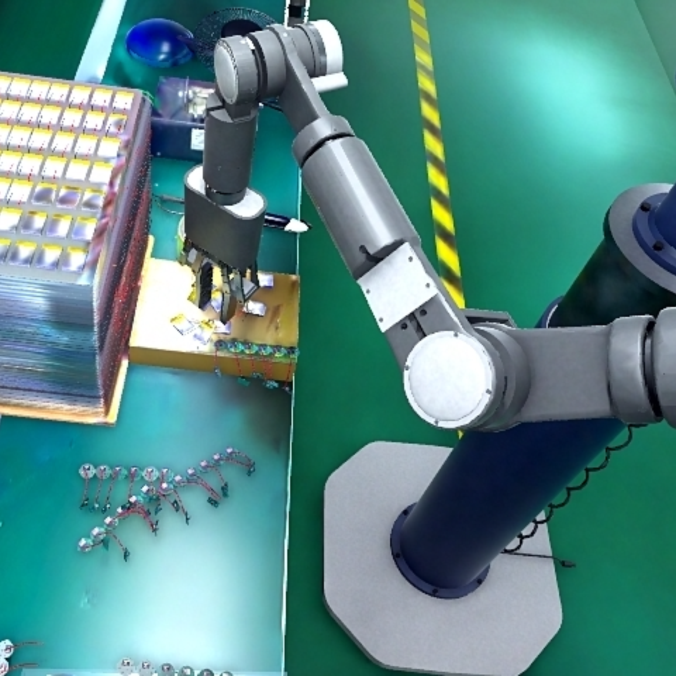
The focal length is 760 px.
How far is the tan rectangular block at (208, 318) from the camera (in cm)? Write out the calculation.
Physical size ~ 20.9 cm
Opposite edges: (135, 310), (298, 328)
Apparent size = sqrt((298 - 135)**2 + (328 - 310)**2) = 164 px
Depth = focal length * physical size / apparent size = 760 * 20.9 / 164 = 96.9 cm
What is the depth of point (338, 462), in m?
1.757
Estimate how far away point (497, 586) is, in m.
1.577
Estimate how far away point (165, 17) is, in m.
1.428
